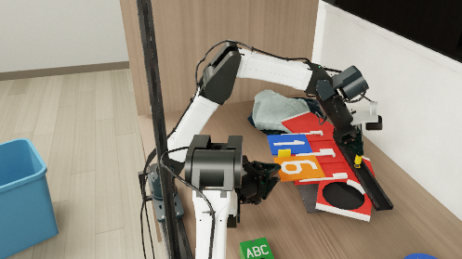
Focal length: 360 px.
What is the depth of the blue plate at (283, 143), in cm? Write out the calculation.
Physical size ≈ 12.1 cm
Opposite edges: (269, 145), (308, 143)
Size in the image = √((308 − 269)² + (145 − 143)²) = 39 px
Depth = focal length × physical size ÷ size in the image = 360 × 12.1 ÷ 39 = 111.7 cm
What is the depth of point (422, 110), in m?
1.110
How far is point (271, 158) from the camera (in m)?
1.257
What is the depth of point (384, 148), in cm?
131.0
